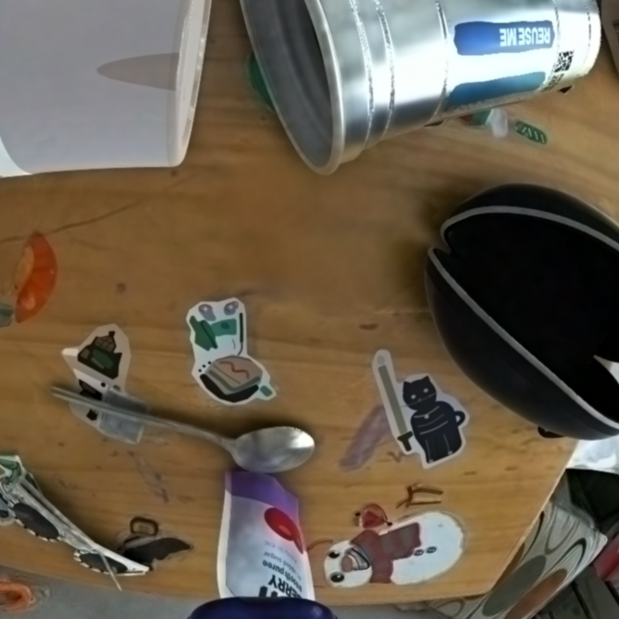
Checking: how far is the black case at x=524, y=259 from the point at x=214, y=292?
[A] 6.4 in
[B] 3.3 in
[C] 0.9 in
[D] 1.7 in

[A] 6.4 in

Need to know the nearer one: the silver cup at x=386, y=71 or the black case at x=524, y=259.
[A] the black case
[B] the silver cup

[B] the silver cup

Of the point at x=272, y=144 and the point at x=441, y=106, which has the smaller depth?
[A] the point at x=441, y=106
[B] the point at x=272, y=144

[A] the point at x=441, y=106

